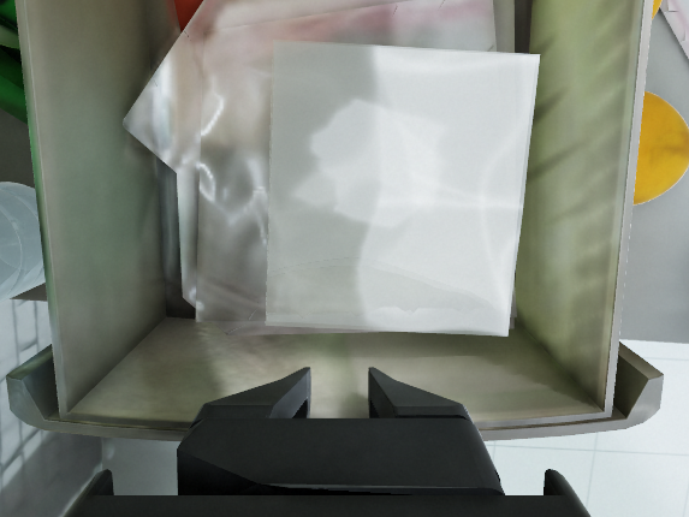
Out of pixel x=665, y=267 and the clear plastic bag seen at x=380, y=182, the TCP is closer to the clear plastic bag seen at x=380, y=182.
